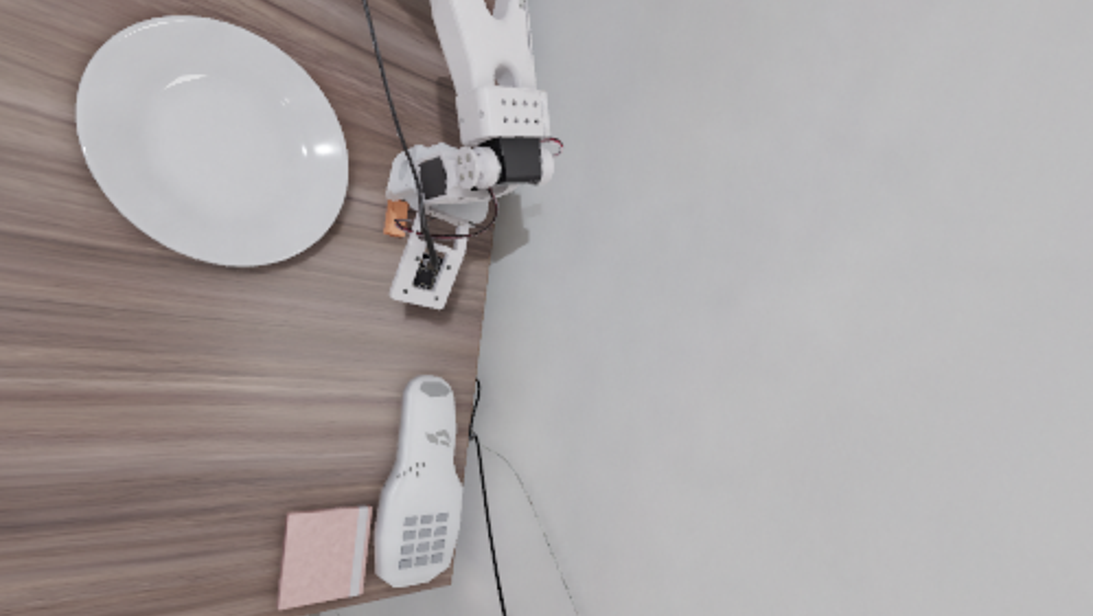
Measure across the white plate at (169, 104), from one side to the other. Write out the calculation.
Actual size ≈ 17.1 cm
Edges: (131, 221), (293, 59)
Size in pixels = √((293 - 131)² + (221 - 59)²) = 229 px
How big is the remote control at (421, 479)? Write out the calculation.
Actual size ≈ 20.6 cm
Edges: (410, 585), (433, 377)
Size in pixels = √((433 - 410)² + (585 - 377)²) = 209 px
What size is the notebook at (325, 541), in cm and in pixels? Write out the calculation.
Actual size ≈ 8.6 cm
Edges: (319, 602), (329, 508)
Size in pixels = √((329 - 319)² + (602 - 508)²) = 95 px
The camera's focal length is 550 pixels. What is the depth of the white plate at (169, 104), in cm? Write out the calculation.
Depth = focal length · actual size / size in pixels = 550 · 17.1 / 229 = 41.1 cm
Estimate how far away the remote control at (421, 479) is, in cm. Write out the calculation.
Depth = focal length · actual size / size in pixels = 550 · 20.6 / 209 = 54.2 cm
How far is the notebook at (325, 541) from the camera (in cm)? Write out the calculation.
Depth = focal length · actual size / size in pixels = 550 · 8.6 / 95 = 49.8 cm
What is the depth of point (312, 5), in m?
0.454
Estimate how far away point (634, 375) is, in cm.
44.1
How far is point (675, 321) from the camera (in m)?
0.414
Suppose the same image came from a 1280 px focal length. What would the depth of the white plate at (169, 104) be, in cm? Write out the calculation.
Depth = focal length · actual size / size in pixels = 1280 · 17.1 / 229 = 95.6 cm
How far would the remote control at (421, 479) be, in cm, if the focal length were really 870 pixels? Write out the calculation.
Depth = focal length · actual size / size in pixels = 870 · 20.6 / 209 = 85.8 cm
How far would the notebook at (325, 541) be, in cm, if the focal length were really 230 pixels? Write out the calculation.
Depth = focal length · actual size / size in pixels = 230 · 8.6 / 95 = 20.8 cm
